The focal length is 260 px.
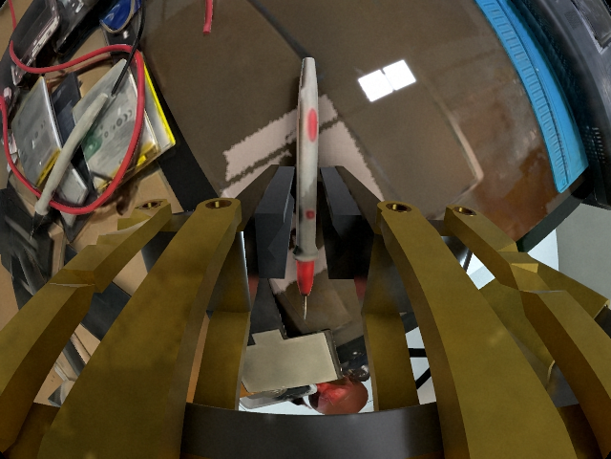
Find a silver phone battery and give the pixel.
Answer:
(35, 116)

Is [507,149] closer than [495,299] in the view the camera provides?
Yes

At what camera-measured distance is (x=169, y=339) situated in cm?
2.0

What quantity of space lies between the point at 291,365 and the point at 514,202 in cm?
20.6

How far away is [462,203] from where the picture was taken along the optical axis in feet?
0.49

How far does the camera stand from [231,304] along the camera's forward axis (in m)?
0.06

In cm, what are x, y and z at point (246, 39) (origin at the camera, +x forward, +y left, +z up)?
(12.6, 3.6, 11.5)

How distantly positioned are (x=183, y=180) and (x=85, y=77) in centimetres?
13.8

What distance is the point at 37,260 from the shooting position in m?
0.14

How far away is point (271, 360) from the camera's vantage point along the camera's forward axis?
17.4 cm

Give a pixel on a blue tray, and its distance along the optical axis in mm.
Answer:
(546, 114), 128 mm

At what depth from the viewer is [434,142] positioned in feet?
0.46

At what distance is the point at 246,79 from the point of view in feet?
0.43

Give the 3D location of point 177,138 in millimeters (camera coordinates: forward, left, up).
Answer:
(140, 79, 56)

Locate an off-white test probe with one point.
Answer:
[58,169]

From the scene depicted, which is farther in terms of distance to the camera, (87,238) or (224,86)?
(87,238)

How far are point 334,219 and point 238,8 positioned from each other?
6.15 inches

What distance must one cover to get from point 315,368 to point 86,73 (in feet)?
0.98

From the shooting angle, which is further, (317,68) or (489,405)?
(317,68)

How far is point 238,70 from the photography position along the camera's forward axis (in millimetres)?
131
